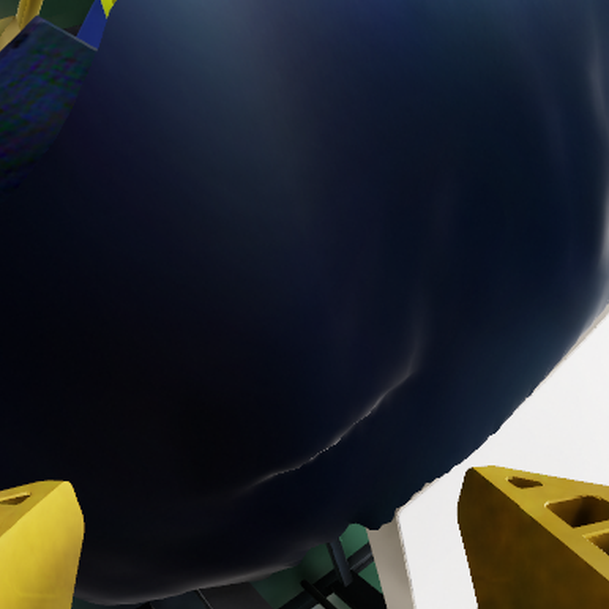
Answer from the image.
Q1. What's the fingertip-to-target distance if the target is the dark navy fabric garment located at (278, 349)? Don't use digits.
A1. ninety-five millimetres

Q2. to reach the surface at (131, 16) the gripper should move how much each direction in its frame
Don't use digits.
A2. fifty-two millimetres to the left, one hundred nine millimetres up, one hundred forty millimetres forward

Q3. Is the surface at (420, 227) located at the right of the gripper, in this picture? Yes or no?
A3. yes

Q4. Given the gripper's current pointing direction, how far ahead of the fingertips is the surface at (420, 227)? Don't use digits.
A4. one hundred seventy-four millimetres

